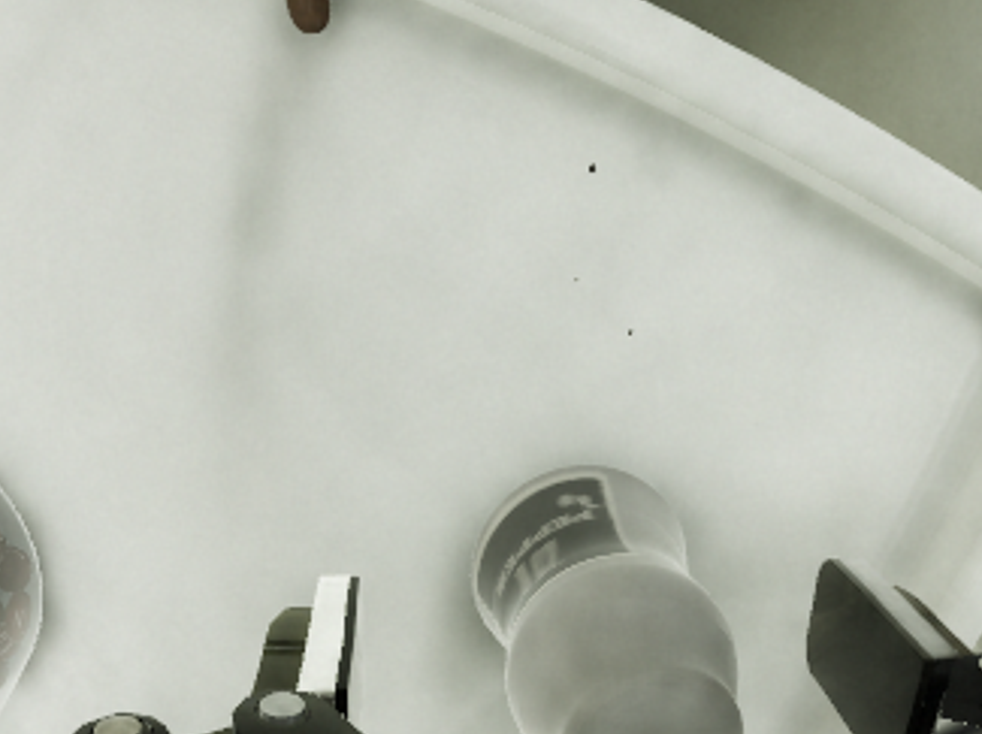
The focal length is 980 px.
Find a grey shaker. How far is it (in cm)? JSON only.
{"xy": [584, 702], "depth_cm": 13.0}
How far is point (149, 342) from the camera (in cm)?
18.9
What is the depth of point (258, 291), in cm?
18.6
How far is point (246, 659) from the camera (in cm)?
20.5
